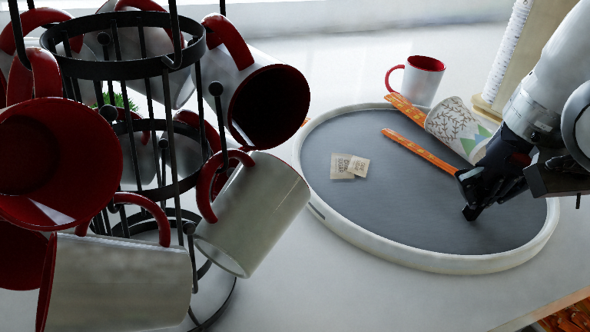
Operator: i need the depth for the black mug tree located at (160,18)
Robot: 409 millimetres
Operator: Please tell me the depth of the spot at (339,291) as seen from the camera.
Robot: 550 millimetres
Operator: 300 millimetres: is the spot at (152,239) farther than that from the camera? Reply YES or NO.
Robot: YES
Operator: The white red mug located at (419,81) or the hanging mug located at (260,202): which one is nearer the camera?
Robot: the hanging mug
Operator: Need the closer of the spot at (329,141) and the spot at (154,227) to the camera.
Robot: the spot at (154,227)
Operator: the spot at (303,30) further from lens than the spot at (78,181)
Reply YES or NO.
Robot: YES
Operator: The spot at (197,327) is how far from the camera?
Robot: 474 millimetres
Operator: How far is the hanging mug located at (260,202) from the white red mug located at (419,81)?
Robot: 632 millimetres
